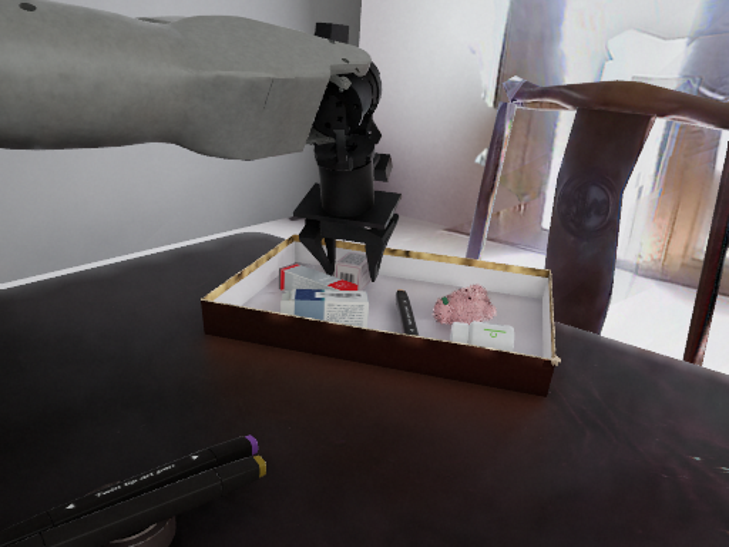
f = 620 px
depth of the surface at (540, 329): 64.8 centimetres
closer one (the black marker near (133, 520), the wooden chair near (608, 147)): the black marker
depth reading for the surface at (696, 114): 90.1 centimetres
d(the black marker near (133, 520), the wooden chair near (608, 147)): 89.0 centimetres
